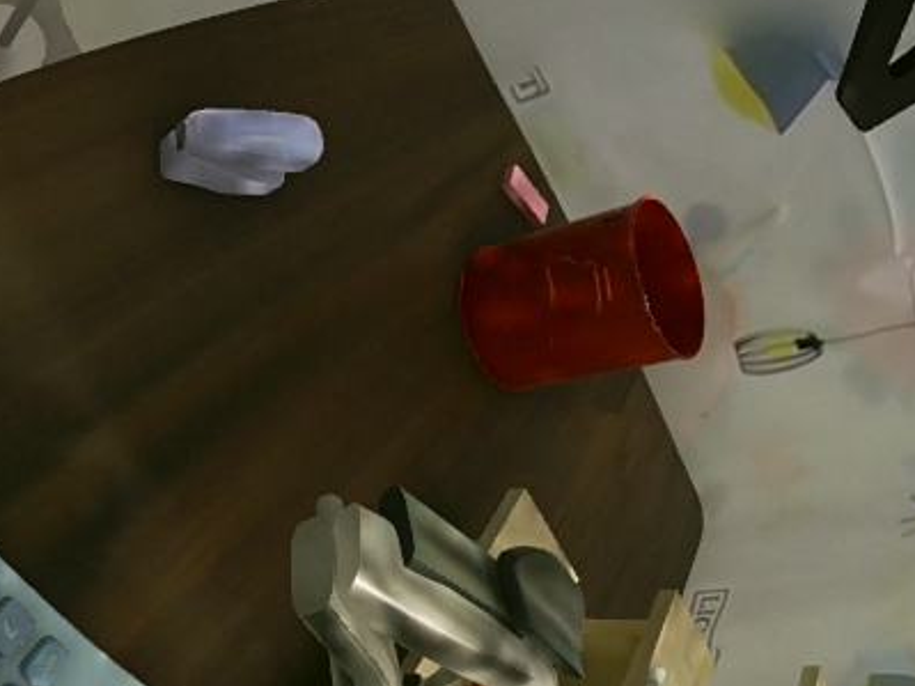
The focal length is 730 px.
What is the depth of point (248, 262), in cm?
33.6
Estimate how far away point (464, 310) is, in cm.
44.3
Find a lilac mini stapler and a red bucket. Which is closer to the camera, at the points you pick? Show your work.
Lilac mini stapler: pixel (221, 147), depth ≈ 29.5 cm
Red bucket: pixel (579, 294), depth ≈ 38.8 cm
Depths: 29.5 < 38.8
Answer: lilac mini stapler
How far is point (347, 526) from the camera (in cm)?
9.6
